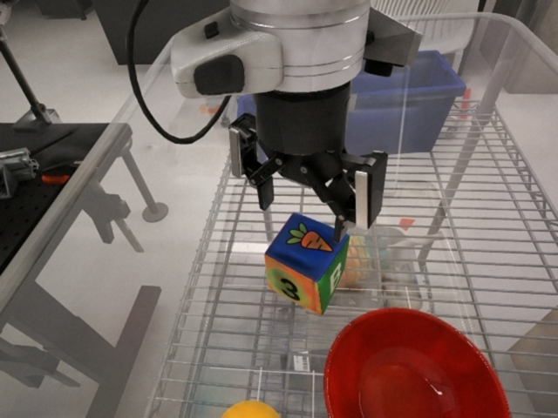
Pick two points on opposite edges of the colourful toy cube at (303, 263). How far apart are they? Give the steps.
Physical span ≈ 10.2 cm
Endpoints: (287, 297), (322, 223)
Apparent span = √((322 - 287)² + (297 - 223)²) = 82 px
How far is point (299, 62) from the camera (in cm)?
20.0
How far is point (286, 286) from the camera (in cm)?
40.2
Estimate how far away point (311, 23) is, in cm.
18.5
